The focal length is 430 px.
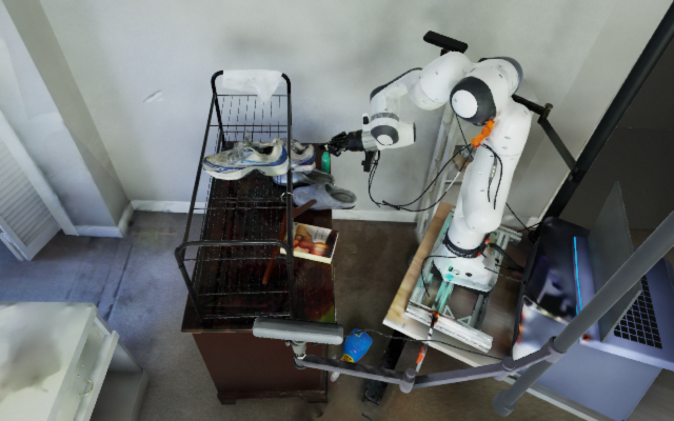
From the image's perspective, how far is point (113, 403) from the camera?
6.073ft

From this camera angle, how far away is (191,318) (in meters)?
1.38

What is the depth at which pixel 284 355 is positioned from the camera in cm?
160.4

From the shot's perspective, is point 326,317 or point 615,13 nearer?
point 326,317

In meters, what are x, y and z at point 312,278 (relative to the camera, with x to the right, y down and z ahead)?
(-0.086, 0.237, 1.501)

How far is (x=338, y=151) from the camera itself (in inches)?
59.37

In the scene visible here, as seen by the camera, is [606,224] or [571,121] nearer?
[606,224]

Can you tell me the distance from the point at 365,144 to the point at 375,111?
14.0 centimetres

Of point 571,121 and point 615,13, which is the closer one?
point 615,13

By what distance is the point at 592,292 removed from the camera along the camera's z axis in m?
1.21

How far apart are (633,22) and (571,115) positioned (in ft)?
1.55

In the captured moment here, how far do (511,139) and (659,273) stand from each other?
67.4cm

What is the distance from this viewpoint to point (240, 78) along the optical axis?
1598 millimetres

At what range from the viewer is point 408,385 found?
86.0 cm

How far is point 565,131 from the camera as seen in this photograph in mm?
2222

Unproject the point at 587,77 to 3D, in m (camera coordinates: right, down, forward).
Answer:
(1.155, -0.615, 1.990)

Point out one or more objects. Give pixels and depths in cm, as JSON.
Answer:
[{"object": "black metal shoe rack", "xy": [179, 258], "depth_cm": 110.8}, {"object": "white cloth", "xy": [241, 79], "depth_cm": 160.2}, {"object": "book", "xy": [309, 245], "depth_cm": 155.7}]

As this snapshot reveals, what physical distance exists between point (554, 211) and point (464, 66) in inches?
28.41
